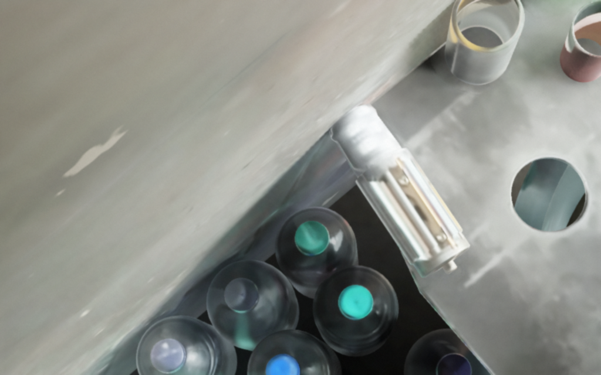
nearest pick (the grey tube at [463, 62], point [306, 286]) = the grey tube at [463, 62]
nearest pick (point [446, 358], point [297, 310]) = point [446, 358]
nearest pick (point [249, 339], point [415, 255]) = point [415, 255]
